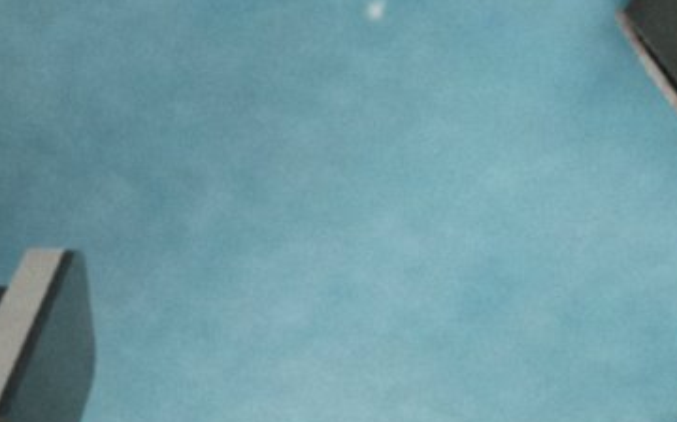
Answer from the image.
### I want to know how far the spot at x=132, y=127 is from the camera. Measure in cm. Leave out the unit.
31.0

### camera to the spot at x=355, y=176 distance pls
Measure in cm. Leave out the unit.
32.2

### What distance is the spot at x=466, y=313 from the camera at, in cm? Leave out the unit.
35.7

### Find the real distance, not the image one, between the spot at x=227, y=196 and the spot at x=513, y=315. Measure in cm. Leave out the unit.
11.3

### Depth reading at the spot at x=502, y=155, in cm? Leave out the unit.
31.9

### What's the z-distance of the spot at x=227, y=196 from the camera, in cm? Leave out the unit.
32.6

